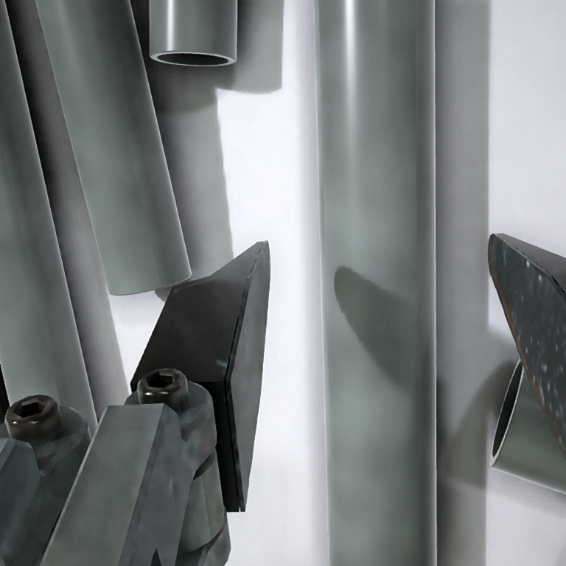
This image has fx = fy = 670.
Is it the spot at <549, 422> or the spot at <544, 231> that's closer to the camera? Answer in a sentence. Of the spot at <549, 422> and the spot at <544, 231>, the lower depth value goes to the spot at <549, 422>.
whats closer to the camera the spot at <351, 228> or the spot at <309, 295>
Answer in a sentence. In this photo, of the spot at <351, 228> and the spot at <309, 295>, the one closer to the camera is the spot at <351, 228>.
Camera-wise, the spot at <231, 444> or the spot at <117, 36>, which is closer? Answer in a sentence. For the spot at <231, 444> versus the spot at <117, 36>, closer to the camera is the spot at <231, 444>.
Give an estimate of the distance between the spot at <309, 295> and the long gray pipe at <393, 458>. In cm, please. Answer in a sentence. The straight-line distance between the spot at <309, 295> and the long gray pipe at <393, 458> is 4.8 cm.
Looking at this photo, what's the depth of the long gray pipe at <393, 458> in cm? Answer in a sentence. Seen from the camera, the long gray pipe at <393, 458> lies at a depth of 15.0 cm.
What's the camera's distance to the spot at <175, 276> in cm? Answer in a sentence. The photo places the spot at <175, 276> at a depth of 17.0 cm.
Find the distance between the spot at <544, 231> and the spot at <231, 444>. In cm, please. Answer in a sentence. distance from the spot at <544, 231> to the spot at <231, 444> is roughly 10.5 cm
